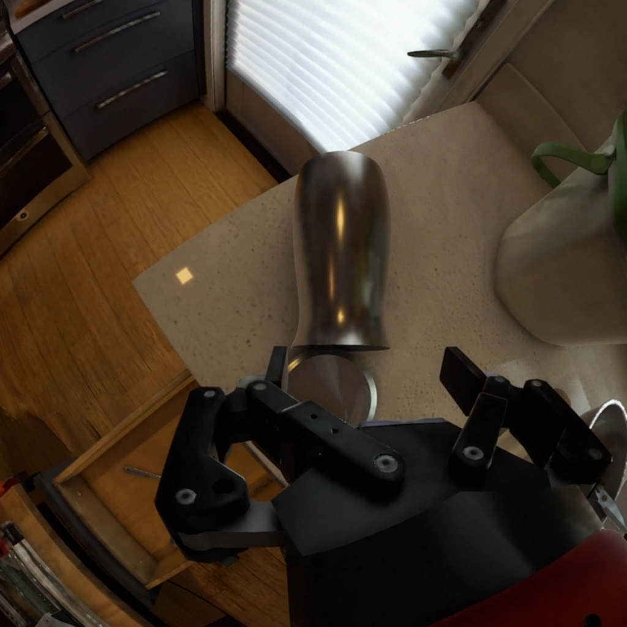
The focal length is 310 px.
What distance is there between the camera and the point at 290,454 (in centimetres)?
9.4

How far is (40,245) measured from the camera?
1.031 metres

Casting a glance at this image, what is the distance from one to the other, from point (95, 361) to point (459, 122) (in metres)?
1.362

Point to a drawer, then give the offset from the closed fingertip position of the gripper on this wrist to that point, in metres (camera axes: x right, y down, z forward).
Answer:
(155, 81), offset (-0.722, -1.037, 0.788)

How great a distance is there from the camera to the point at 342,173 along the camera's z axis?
221 millimetres

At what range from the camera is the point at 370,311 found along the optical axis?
0.215 m

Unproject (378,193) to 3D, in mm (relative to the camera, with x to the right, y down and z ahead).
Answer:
(51, -94, 228)

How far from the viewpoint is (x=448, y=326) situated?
309mm

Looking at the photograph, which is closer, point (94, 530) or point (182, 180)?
point (94, 530)

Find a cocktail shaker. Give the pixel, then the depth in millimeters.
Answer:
(340,237), 214 millimeters

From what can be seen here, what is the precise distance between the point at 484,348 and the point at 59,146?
147.7 cm

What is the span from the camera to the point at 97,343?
1.029 m

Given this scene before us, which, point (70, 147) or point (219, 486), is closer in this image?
point (219, 486)

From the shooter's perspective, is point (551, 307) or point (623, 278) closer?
point (623, 278)

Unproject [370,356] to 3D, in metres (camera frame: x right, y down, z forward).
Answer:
(0.054, 0.040, 0.285)

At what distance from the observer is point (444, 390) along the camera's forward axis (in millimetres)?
294

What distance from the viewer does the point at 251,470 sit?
0.519 metres

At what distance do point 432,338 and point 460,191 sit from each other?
0.676 feet

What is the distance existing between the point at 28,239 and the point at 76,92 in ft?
2.454
